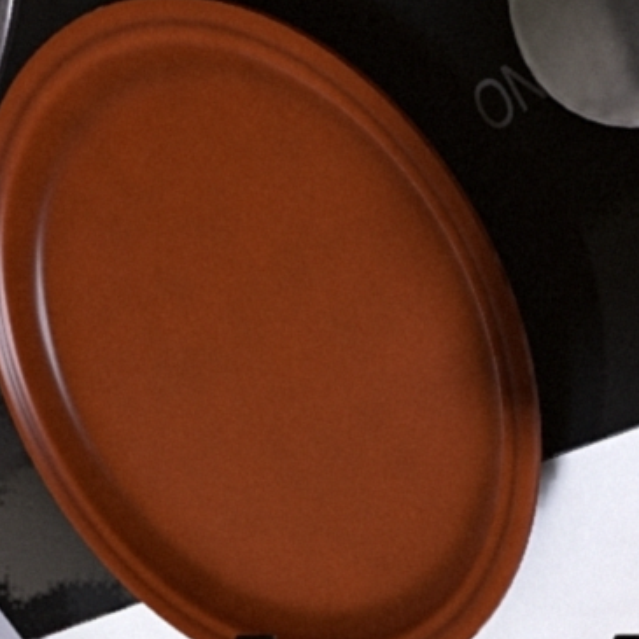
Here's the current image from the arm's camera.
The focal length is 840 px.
- Is point (231, 575) located more distant from the camera compared to point (252, 195)?
- yes
- Tell me how far it is between the reddish-brown plate @ (273, 443) and point (394, 181). A rough figure will do. Tell me briefly.
- Straight line: 0.07 m.
- Are the camera and point (58, 79) less than 0.3 m apart?
- yes
- From where this photo was taken, how far away is the reddish-brown plate @ (273, 443)? A rough figure will do. Answer in a sentence.
- It's 0.18 m away.
